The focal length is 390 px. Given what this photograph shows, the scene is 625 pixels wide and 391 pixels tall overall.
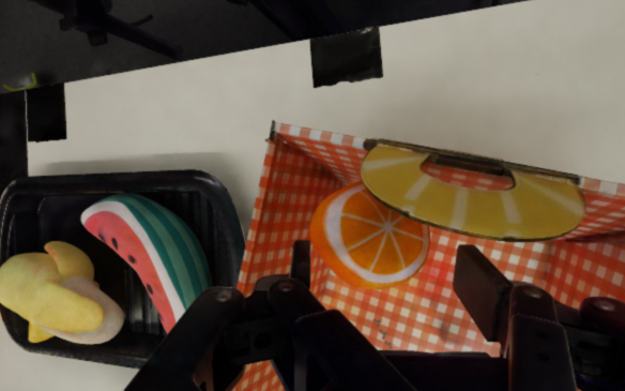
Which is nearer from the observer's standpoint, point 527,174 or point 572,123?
point 527,174

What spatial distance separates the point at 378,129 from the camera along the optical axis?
267 millimetres

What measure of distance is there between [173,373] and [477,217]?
0.338 ft

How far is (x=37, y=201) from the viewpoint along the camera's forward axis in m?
0.365

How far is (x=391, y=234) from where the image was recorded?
0.181m

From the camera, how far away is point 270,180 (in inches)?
7.34

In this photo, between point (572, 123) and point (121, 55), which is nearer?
point (572, 123)

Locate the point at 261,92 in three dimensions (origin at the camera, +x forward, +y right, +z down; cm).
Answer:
(29.4, -3.8, -7.8)

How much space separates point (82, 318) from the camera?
28.1 cm

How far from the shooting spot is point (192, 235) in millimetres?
301

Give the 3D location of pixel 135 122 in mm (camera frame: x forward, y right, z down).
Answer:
(333, -151, -62)

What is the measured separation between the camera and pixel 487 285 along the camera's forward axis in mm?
136

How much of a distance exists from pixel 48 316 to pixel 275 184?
216 millimetres

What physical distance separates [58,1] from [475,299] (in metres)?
0.427

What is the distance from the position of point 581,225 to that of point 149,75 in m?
0.322

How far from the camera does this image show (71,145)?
1.172ft
